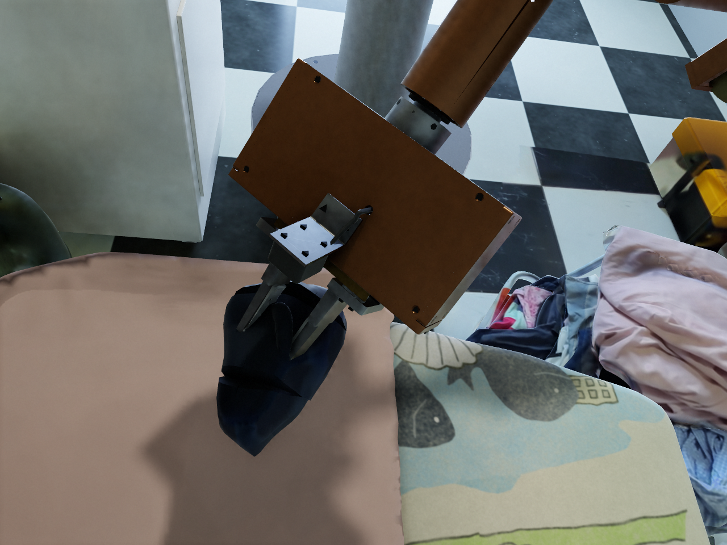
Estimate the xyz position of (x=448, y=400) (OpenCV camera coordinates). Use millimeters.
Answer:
(79, 119, 514)

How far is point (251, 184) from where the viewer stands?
0.338 metres

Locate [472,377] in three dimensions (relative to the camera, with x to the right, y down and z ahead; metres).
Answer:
(0.104, 0.101, 0.531)

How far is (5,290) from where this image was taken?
0.504 m

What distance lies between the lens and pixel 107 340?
0.492 metres

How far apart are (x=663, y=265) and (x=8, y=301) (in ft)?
3.321

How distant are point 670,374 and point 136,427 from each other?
0.760 metres

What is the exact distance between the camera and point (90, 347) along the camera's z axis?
486 millimetres

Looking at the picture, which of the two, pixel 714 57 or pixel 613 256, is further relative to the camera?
pixel 613 256

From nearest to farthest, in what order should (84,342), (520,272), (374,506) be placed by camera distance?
(374,506) → (84,342) → (520,272)

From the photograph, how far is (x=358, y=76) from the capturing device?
3.714 feet

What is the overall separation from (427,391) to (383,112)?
0.816 m

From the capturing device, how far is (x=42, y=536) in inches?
15.85

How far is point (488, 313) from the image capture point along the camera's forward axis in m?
1.163

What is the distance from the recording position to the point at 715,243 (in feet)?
5.763

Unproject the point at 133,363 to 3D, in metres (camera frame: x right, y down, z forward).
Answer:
(-0.201, 0.079, 0.484)

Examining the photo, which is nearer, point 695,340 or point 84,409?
point 84,409

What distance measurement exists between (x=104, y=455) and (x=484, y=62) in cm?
39.9

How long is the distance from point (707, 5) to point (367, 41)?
771mm

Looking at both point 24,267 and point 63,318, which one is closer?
point 63,318

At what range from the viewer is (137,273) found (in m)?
0.534

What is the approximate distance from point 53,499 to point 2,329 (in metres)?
0.160

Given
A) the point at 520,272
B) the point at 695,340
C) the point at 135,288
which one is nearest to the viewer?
the point at 135,288
